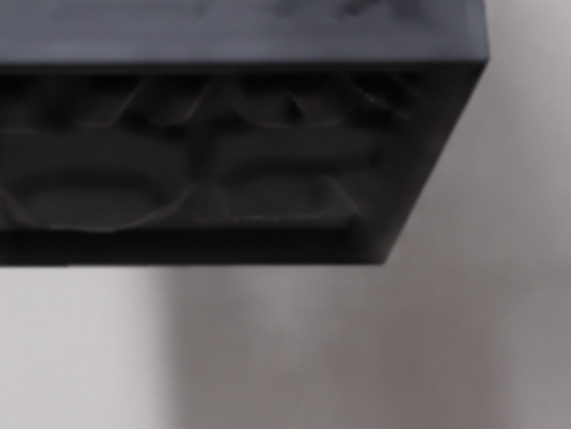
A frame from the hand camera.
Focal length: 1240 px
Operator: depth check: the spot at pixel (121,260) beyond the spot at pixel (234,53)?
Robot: yes
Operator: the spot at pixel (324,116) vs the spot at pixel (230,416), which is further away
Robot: The spot at pixel (230,416) is further.
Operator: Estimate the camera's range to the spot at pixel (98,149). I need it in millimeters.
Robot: I'd estimate 124 mm.
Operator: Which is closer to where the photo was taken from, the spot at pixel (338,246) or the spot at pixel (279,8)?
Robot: Closer: the spot at pixel (279,8)
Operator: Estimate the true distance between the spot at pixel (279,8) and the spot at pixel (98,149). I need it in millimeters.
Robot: I get 27 mm.
